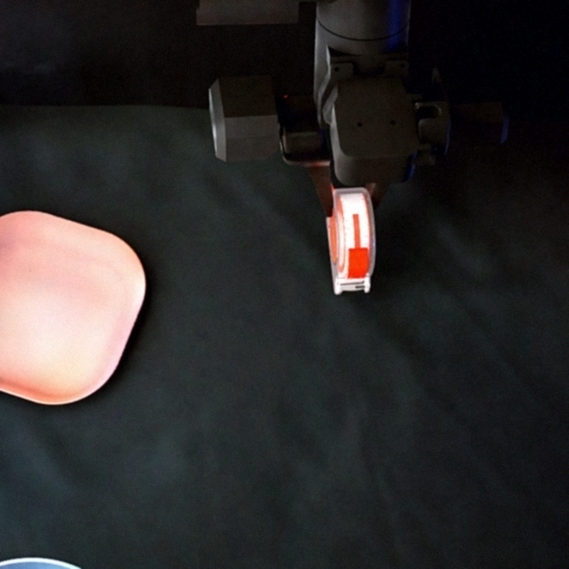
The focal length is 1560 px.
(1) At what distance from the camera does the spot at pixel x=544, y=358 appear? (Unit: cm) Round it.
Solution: 108
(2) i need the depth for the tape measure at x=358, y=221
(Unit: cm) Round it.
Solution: 102
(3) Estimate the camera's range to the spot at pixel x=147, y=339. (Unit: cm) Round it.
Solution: 110
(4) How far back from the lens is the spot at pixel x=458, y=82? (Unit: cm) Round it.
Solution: 100
